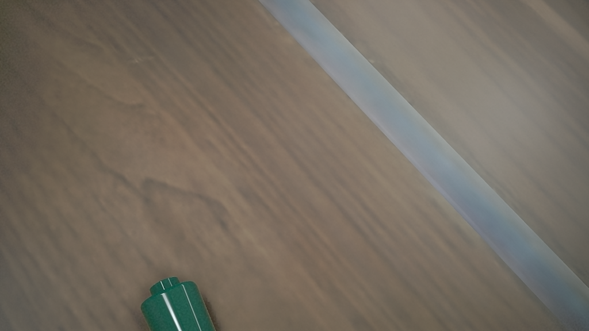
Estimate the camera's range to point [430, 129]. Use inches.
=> 9.9 in
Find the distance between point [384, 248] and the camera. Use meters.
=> 0.224 m
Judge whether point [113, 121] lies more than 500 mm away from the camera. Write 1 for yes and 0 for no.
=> 0
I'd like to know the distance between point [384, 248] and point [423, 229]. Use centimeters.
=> 1.7 cm
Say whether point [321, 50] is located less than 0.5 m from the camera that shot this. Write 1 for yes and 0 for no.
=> 1
